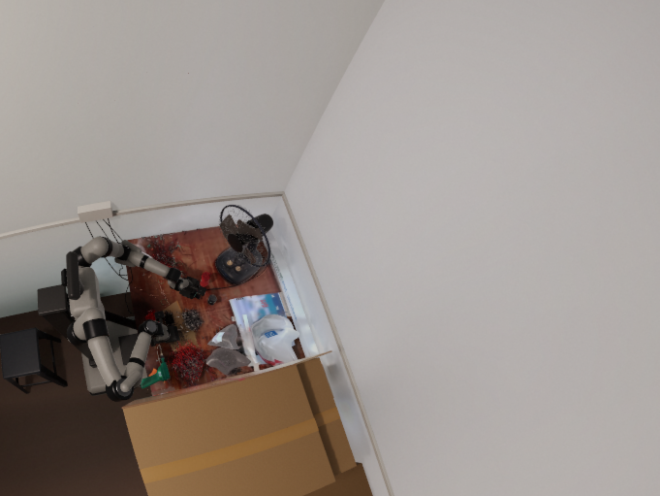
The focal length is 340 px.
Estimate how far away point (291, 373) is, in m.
1.257
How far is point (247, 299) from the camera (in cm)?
188.6
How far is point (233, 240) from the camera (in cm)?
160.0
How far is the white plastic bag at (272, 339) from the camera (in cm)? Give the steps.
Physical span ≈ 24.4 cm
Endpoints: (253, 345), (298, 332)
Span in the image = √((298 - 253)² + (345 - 332)²) = 47 px
Depth = focal length · physical span / span in the image = 340 · 24.4 / 47 = 176.5 cm
